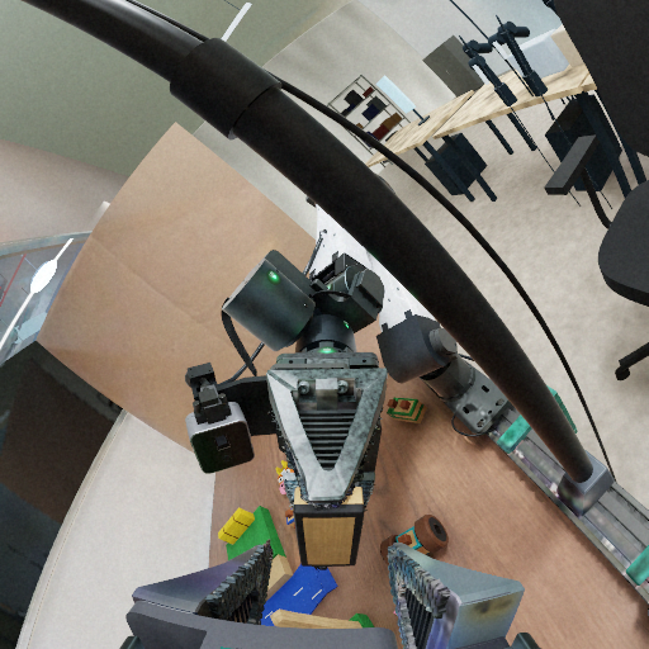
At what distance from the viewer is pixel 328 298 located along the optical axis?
0.31m

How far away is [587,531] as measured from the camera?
210mm

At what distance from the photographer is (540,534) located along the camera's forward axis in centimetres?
26.2

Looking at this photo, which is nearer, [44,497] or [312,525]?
[312,525]

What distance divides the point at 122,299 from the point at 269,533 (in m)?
0.74

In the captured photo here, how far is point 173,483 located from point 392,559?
0.98 m

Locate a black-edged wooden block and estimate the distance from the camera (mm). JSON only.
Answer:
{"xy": [318, 549], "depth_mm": 146}

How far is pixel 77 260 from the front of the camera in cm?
78.5

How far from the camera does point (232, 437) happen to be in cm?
21.0

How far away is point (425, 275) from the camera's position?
129 millimetres

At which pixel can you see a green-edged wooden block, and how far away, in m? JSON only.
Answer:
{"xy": [401, 408], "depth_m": 0.548}

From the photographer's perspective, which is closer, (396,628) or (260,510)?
(396,628)

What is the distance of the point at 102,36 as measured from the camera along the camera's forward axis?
0.256 feet

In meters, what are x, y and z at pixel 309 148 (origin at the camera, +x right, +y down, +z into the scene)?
(-0.005, -0.061, 0.105)

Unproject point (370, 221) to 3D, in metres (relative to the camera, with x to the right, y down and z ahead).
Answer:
(0.017, -0.038, 0.118)

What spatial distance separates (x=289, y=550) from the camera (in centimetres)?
54.5

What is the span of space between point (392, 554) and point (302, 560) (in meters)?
0.06

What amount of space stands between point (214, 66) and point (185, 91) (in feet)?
0.05

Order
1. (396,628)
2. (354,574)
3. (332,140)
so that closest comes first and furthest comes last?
(332,140) < (396,628) < (354,574)
